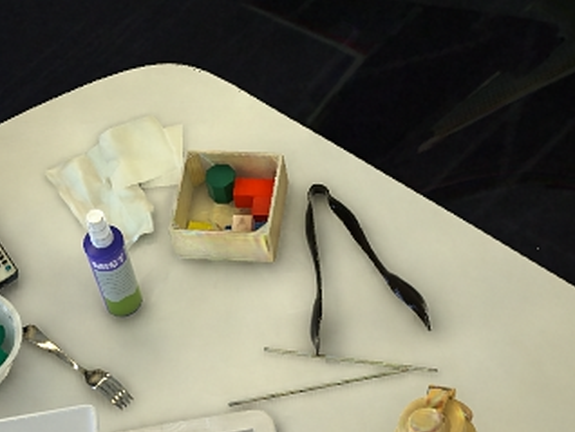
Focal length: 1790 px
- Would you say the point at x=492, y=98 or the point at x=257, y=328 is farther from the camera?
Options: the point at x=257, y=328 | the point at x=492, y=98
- the point at x=492, y=98
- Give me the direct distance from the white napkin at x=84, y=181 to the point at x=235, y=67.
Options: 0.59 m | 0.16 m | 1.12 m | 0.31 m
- 1.12 m
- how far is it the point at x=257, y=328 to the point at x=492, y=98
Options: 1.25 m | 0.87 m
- 1.25 m
